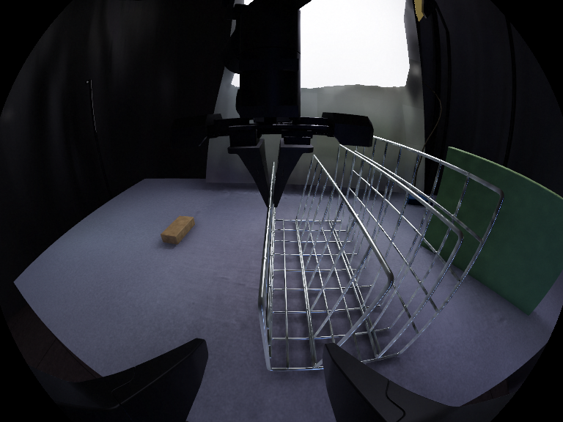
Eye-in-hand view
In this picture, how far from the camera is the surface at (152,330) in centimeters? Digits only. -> 14.7
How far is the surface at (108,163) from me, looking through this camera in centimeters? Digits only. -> 125.6
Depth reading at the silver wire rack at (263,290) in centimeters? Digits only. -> 8.5
